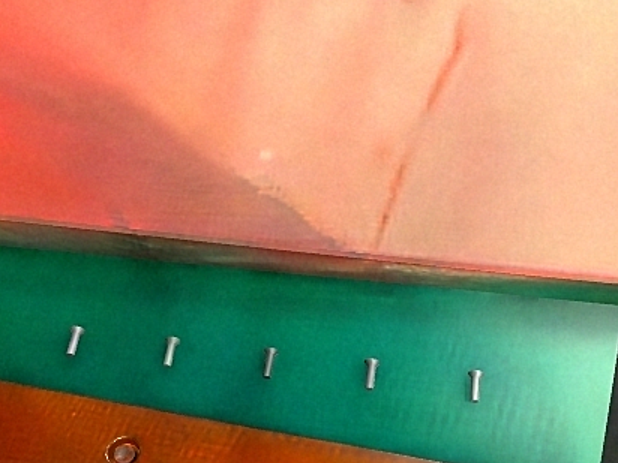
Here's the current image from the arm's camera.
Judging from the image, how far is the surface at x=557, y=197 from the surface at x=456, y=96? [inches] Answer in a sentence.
The segment joining the surface at x=557, y=197 and the surface at x=456, y=96 has a length of 2.4 inches.
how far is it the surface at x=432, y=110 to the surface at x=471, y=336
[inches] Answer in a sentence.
The surface at x=432, y=110 and the surface at x=471, y=336 are 3.9 inches apart.
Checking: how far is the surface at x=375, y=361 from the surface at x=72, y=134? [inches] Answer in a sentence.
The actual distance between the surface at x=375, y=361 and the surface at x=72, y=134 is close to 6.0 inches.
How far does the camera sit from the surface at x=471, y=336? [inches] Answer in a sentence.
The surface at x=471, y=336 appears at a camera distance of 13.7 inches.
